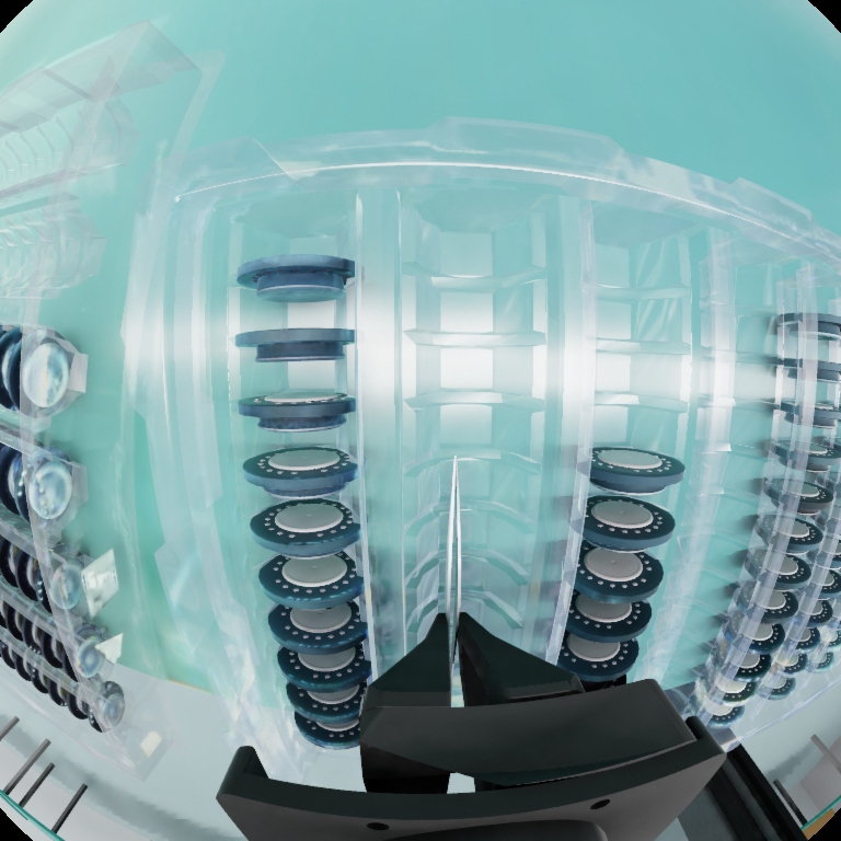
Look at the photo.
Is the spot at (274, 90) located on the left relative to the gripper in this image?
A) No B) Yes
B
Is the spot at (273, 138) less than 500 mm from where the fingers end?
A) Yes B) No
A
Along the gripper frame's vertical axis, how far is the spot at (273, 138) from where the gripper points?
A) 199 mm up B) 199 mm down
A
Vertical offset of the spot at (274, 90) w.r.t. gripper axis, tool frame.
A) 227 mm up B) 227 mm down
A
